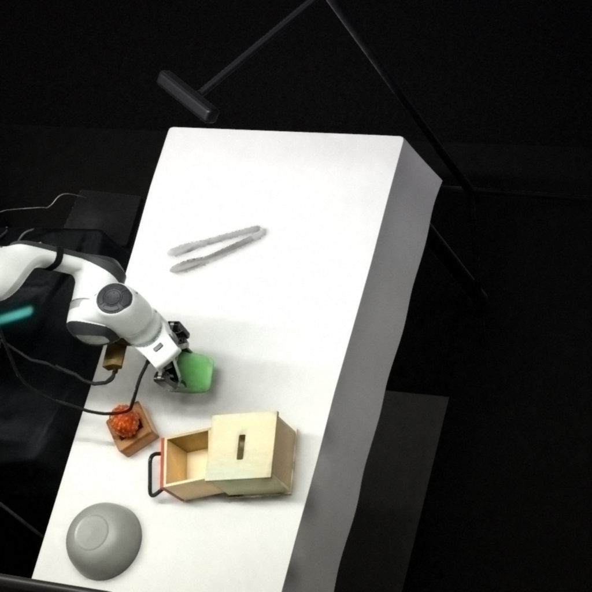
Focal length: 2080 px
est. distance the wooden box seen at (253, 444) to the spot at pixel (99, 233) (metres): 0.74
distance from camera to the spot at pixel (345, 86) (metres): 5.63
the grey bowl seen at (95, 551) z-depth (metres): 4.36
